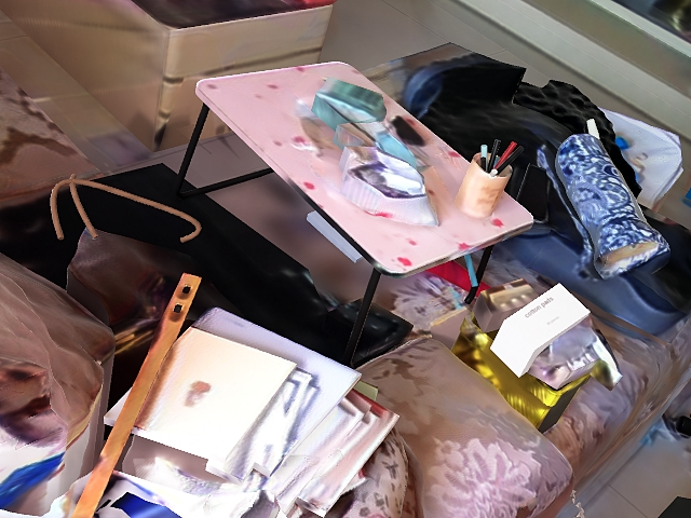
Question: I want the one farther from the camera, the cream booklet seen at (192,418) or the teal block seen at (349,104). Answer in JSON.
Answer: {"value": "teal block"}

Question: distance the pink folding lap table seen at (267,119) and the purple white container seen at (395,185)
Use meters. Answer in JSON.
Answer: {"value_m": 0.31}

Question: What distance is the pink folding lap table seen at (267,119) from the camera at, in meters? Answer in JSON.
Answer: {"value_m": 1.54}

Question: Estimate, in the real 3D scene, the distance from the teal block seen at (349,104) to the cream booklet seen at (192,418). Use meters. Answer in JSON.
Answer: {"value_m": 0.83}

